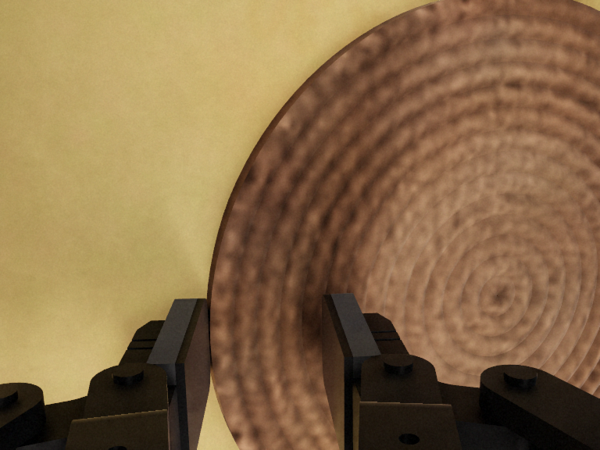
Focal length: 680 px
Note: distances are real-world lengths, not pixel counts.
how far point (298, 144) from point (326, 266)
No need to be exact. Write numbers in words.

Three centimetres.

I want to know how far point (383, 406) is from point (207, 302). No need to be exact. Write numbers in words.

Seven centimetres.

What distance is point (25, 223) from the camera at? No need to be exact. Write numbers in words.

Fourteen centimetres.

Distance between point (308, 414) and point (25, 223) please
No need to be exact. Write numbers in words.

Eight centimetres.

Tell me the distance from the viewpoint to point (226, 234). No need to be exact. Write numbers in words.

Fifteen centimetres.

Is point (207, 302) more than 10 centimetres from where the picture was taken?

Yes.

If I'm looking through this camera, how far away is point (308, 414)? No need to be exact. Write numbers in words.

Seventeen centimetres.

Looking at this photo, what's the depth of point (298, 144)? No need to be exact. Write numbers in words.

Fifteen centimetres.

